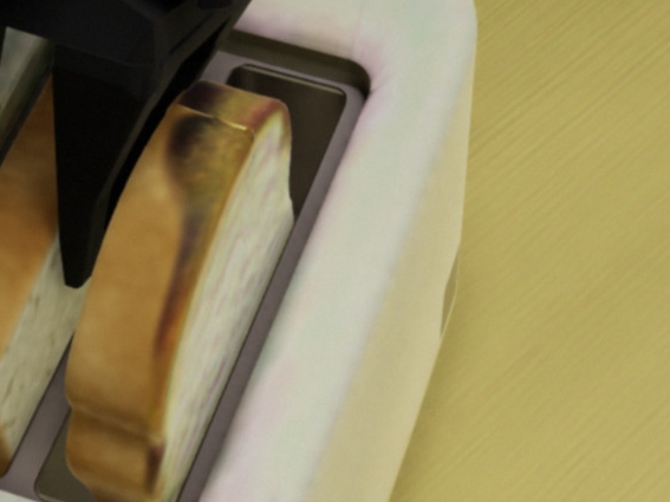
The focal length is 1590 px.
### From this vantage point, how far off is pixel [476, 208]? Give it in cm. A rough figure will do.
58 centimeters

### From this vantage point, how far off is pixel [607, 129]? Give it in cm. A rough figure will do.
60 centimeters

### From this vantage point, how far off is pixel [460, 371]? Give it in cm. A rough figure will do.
55 centimeters

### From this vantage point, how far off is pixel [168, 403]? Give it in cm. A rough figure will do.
33 centimeters

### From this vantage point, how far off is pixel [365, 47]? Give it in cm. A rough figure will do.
42 centimeters

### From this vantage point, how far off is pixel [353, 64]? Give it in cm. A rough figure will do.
42 centimeters

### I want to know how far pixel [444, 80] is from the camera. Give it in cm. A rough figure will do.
41 centimeters

